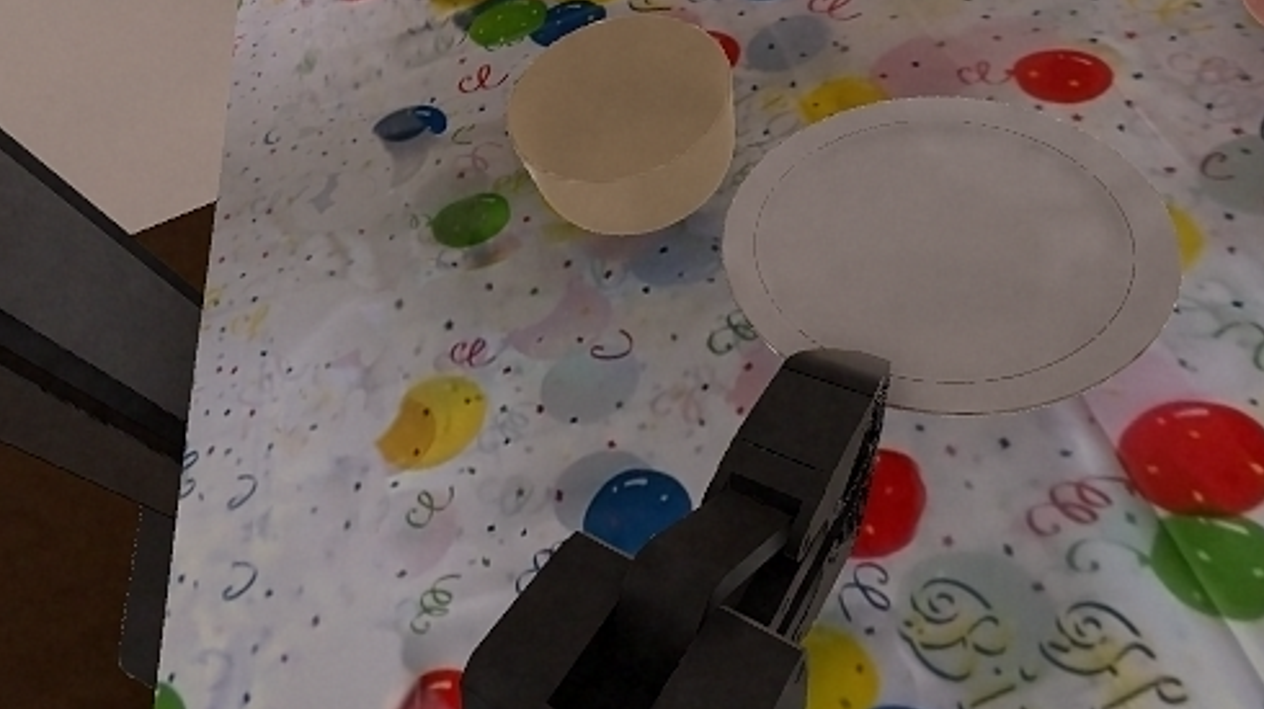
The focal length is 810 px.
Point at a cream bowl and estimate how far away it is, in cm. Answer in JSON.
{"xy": [656, 119], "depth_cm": 43.5}
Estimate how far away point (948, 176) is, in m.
0.323
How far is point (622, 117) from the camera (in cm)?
44.2
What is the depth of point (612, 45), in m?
0.422
